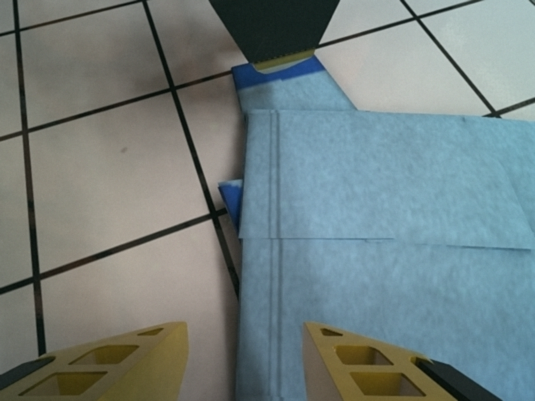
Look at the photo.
the spot at (529, 56) distance from fingertips:
27.7cm
end effector lateral offset to the spot at (124, 10):
Left by 10.9cm
wrist image vertical delta from the gripper axis to the spot at (495, 7):
Up by 17.2cm
the spot at (495, 7) horizontal offset from tool tip:
Right by 19.4cm
